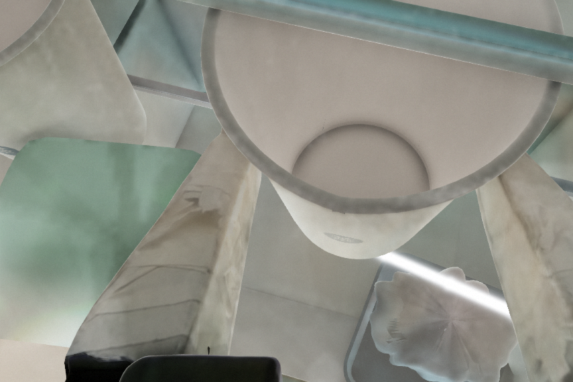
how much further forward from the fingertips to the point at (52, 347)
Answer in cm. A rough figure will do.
7
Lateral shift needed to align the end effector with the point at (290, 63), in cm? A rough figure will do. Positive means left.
+2
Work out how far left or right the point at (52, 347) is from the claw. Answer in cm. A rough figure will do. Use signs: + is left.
+24
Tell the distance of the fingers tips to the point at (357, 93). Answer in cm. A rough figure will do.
3
